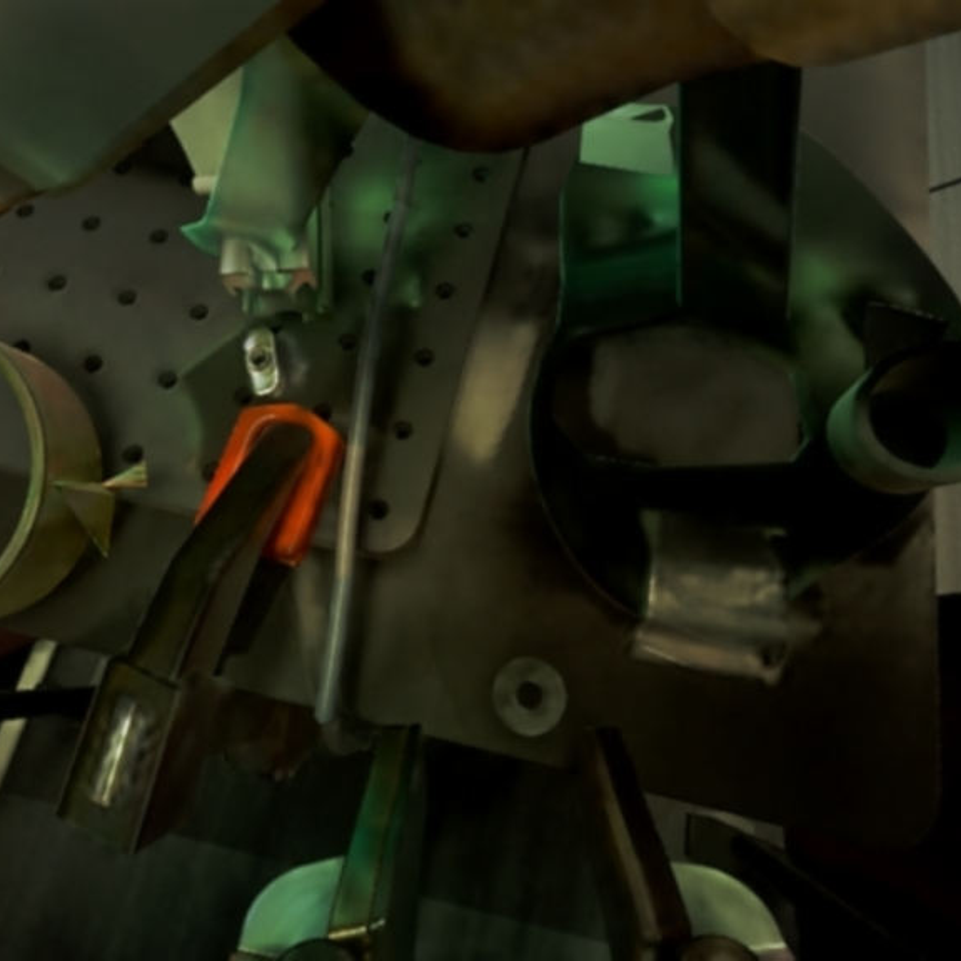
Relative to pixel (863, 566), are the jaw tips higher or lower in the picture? Lower
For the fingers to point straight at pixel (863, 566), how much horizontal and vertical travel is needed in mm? Right: 109 millimeters / up: 9 millimeters
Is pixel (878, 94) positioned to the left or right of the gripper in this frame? Right
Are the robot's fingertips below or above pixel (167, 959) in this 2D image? Above
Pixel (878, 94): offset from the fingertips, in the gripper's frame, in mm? Right: 155 millimeters / up: 164 millimeters / forward: 175 millimeters
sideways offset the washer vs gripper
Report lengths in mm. Right: 12 millimeters
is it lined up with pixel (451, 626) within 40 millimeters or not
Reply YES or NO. YES
